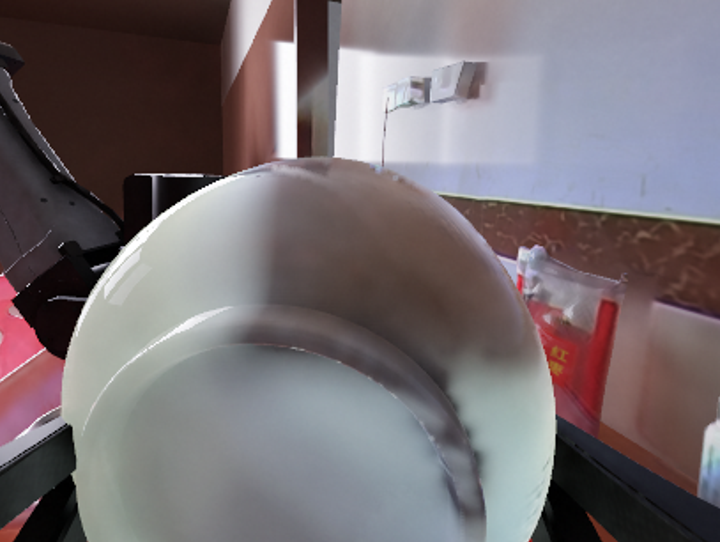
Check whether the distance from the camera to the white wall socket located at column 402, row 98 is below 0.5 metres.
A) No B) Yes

A

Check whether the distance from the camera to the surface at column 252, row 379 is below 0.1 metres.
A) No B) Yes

B

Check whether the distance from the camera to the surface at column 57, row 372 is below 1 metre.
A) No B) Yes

B

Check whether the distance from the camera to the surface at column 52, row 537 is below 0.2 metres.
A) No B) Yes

B

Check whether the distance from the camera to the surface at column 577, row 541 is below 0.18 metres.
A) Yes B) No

A

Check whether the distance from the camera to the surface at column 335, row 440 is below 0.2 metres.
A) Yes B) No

A

